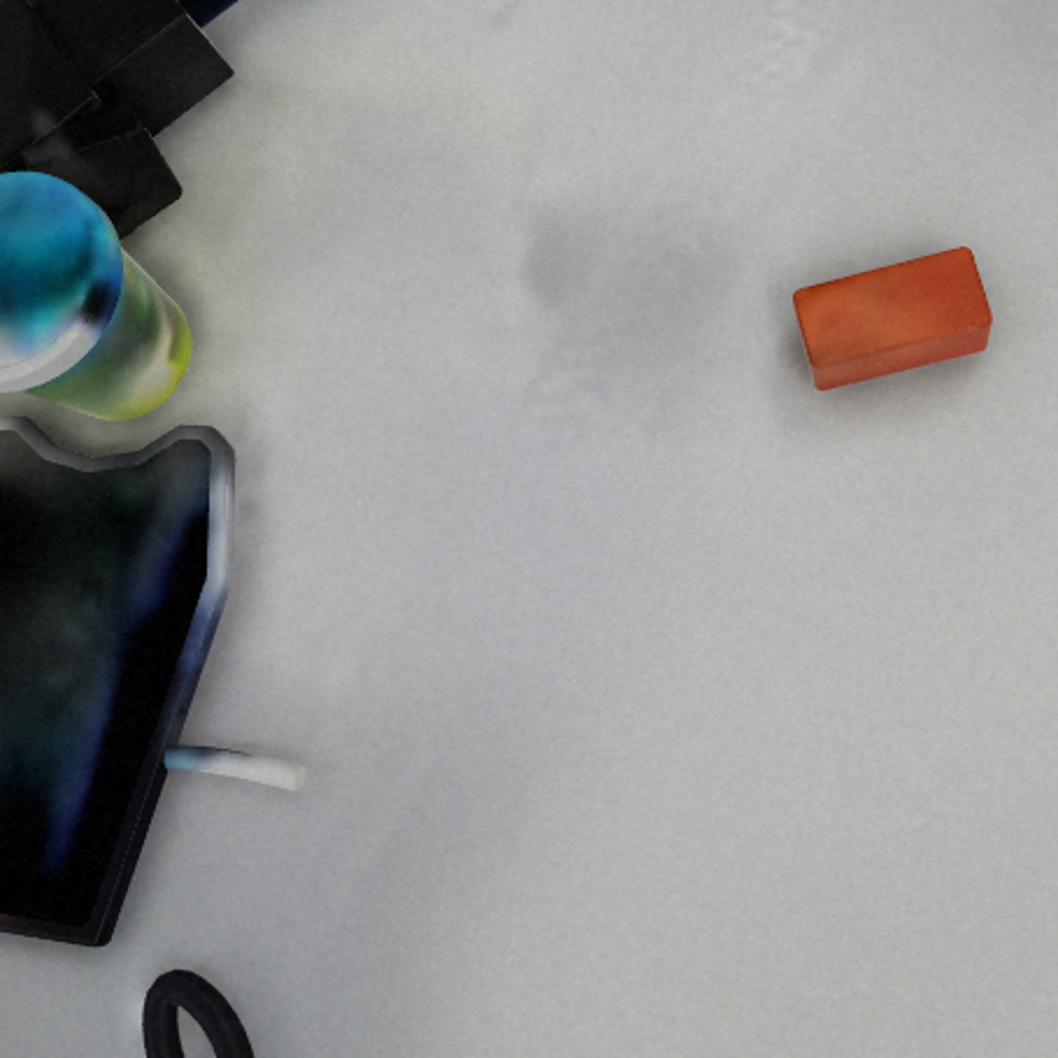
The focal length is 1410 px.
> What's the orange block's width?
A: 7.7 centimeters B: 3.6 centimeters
B
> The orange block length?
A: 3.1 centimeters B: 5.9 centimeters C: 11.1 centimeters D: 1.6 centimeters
B
